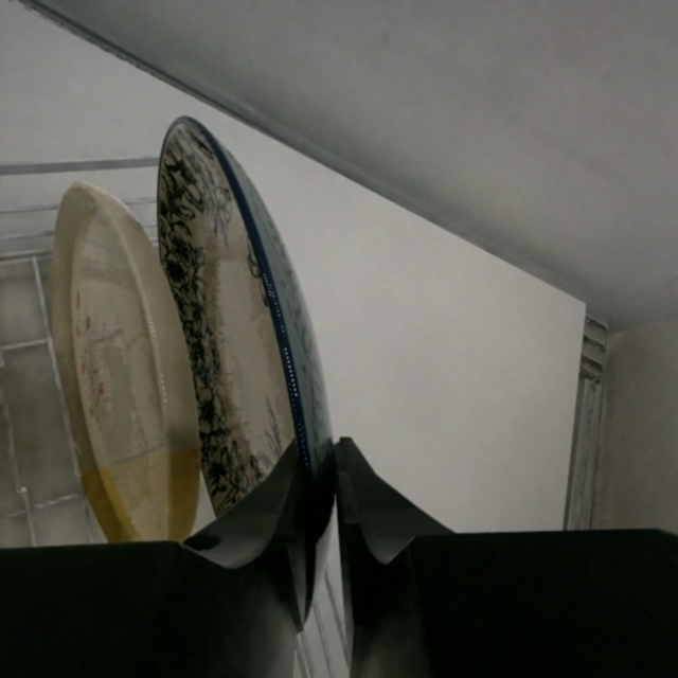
spatial distance the surface at (4, 259) to the surface at (357, 398)	317 mm
3D distance between the surface at (209, 303) and the surface at (172, 166)	76 mm
which nearer the surface at (172, 166) or the surface at (58, 313)	the surface at (172, 166)
dist the surface at (121, 373) to the surface at (548, 463)	484 mm
camera range to the surface at (209, 303)	249 mm
farthest of the surface at (4, 259) and the surface at (121, 373)	the surface at (4, 259)
